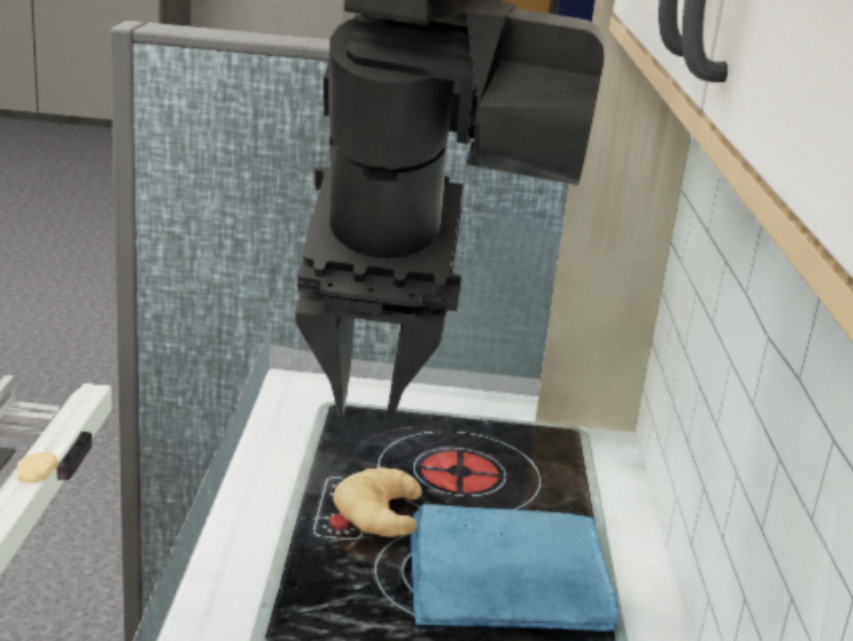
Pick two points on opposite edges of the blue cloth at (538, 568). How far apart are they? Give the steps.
Actual size: about 11.1 cm
Edge pixels: (412, 564), (608, 571)
Size in pixels = sqrt((608 - 412)^2 + (571 - 564)^2) = 196 px
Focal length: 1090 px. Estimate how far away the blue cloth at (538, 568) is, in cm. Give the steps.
Depth = focal length * actual size / size in pixels = 1090 * 11.1 / 196 = 61.7 cm
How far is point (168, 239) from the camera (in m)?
0.897
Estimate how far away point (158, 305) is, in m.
0.920
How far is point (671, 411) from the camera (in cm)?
69.0
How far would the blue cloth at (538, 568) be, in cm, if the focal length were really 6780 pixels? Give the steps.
Depth = focal length * actual size / size in pixels = 6780 * 11.1 / 196 = 384.0 cm
